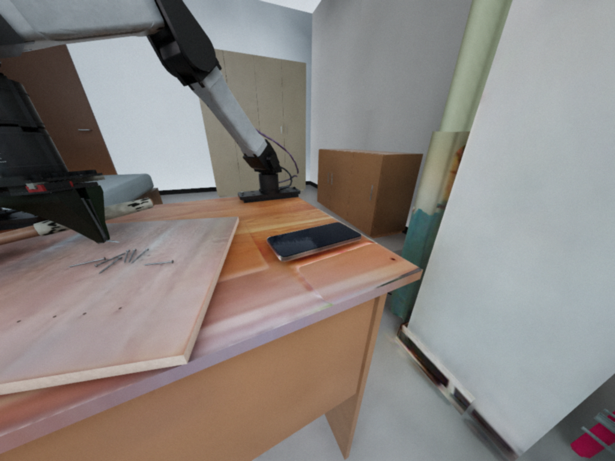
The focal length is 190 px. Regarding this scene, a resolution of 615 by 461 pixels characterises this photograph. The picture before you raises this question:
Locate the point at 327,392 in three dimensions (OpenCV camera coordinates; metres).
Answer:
(0.040, 0.324, 0.382)

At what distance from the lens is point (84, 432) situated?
185 mm

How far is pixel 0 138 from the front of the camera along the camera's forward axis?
0.717 ft

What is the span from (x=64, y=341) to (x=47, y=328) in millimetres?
33

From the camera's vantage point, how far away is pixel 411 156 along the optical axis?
1691mm

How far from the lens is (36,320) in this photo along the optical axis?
186 millimetres

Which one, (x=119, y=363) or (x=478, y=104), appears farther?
(x=478, y=104)

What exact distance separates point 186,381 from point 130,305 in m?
0.104

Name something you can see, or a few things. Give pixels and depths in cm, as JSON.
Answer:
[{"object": "black phone", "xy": [291, 240], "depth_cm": 33.8}]

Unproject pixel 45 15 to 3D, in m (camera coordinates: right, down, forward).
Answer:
(-0.310, -0.254, 0.226)

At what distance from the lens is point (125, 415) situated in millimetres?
198

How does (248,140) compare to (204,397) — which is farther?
(248,140)

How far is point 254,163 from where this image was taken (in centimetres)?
56.2

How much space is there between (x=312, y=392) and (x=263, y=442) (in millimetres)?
121

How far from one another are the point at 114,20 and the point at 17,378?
0.432 metres

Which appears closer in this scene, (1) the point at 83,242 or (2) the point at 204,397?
(2) the point at 204,397

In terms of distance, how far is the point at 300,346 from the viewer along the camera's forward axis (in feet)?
0.931

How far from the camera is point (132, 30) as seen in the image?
29.3cm
